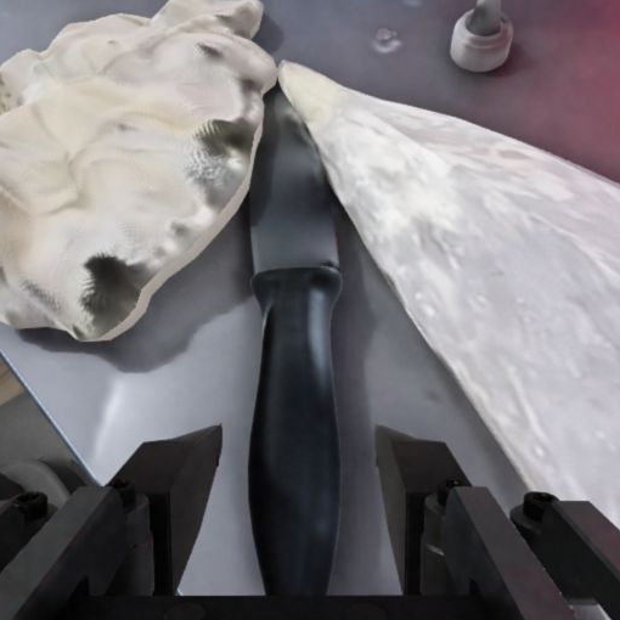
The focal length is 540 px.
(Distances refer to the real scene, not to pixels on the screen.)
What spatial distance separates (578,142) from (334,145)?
0.099 metres

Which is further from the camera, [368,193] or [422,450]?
[368,193]

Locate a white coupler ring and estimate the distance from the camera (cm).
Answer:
[467,44], 23.5 cm

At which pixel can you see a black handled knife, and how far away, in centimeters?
(311, 289), 17.6 centimeters

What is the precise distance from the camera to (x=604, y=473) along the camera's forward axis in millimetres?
147

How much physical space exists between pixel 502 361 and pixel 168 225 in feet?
0.388

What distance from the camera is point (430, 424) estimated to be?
17.7cm

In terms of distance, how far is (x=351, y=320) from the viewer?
0.644ft

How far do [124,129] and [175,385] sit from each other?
0.316ft

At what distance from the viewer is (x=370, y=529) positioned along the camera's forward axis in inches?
6.50

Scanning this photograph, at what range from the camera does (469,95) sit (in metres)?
0.238

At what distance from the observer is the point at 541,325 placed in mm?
167

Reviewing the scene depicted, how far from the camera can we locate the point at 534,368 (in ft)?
0.536

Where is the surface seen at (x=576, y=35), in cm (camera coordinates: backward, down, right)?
(-24.7, -12.5, 12.1)

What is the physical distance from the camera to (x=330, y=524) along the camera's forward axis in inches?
5.82

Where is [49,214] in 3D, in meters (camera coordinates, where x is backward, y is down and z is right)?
(-0.197, -0.034, -0.094)

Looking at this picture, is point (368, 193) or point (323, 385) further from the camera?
point (368, 193)

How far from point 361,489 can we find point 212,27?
0.204 meters

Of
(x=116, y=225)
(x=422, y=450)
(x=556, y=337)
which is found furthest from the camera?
(x=116, y=225)
